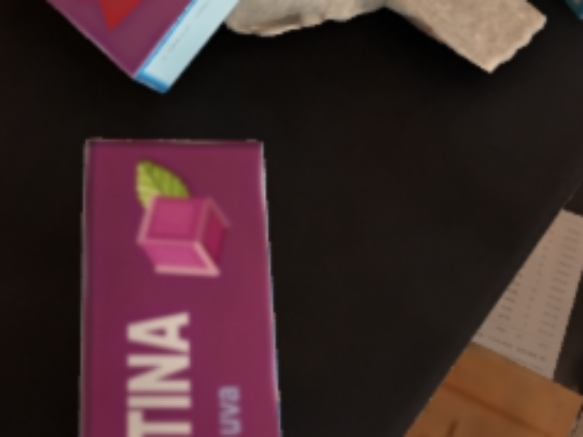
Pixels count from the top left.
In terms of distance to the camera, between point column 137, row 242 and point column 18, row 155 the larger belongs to point column 18, row 155.
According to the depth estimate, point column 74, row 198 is 8.1 inches from the camera.
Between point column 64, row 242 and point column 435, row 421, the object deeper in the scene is point column 435, row 421.
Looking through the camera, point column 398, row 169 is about 8.9 inches away.
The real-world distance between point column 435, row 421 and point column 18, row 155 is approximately 13.9 inches.
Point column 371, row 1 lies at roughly 9.7 inches from the camera.
